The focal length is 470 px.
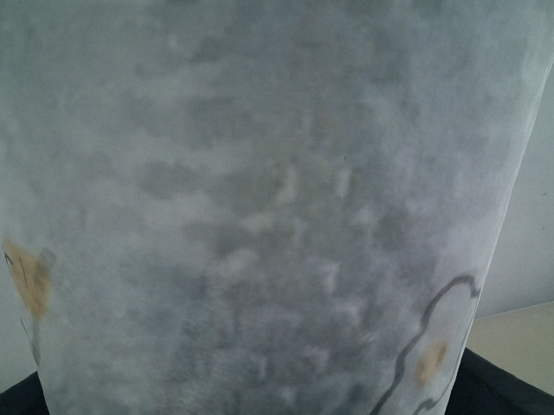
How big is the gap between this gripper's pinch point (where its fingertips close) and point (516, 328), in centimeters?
36.9

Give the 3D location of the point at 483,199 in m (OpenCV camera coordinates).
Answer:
(0.022, -0.001, 0.051)

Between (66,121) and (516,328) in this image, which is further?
(516,328)

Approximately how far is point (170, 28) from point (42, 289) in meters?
0.04

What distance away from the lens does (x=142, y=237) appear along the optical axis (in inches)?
1.71

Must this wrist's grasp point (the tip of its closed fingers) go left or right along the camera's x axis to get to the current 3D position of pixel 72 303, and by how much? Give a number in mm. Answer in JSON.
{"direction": "left", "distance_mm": 17}

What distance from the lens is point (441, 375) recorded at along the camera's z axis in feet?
0.22

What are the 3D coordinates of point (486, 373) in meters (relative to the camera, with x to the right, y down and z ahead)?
(0.041, 0.033, 0.092)

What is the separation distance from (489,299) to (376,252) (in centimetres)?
41.8

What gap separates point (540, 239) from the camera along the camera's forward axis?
400 mm

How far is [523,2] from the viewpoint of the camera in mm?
41

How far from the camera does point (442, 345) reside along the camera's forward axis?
61 mm

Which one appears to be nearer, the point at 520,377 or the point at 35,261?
the point at 35,261

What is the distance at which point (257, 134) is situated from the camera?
3.8cm

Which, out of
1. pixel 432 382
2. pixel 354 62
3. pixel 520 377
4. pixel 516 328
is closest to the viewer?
pixel 354 62

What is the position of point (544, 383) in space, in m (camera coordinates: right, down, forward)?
(0.205, 0.135, 0.358)

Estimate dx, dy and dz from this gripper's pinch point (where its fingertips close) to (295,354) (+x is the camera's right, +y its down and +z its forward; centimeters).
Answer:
(0.7, -2.7, -7.2)

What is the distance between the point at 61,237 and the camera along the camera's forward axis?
4.7cm

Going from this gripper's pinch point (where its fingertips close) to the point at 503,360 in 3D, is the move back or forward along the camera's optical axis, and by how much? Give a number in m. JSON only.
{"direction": "forward", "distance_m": 0.258}

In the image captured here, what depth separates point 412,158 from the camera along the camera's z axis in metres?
0.04

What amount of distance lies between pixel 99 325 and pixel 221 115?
29 mm

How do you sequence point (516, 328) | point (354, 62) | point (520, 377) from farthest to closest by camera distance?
point (516, 328) → point (520, 377) → point (354, 62)

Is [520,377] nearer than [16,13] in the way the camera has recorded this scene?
No

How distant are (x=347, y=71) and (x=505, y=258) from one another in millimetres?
411

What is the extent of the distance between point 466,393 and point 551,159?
33.1cm

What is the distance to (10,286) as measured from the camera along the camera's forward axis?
0.28 m

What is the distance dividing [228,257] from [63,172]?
0.02 m
